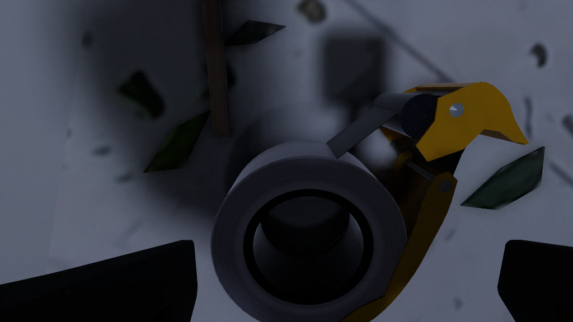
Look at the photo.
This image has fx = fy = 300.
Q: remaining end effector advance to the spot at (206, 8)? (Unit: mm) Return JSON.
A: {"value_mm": 135}
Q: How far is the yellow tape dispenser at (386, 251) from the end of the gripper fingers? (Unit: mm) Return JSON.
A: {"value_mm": 105}
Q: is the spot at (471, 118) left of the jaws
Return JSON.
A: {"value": false}
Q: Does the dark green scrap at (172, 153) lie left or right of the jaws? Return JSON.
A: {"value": "left"}
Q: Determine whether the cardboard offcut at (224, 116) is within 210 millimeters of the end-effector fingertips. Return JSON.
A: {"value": true}
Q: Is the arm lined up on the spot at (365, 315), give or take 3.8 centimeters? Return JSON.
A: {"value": false}
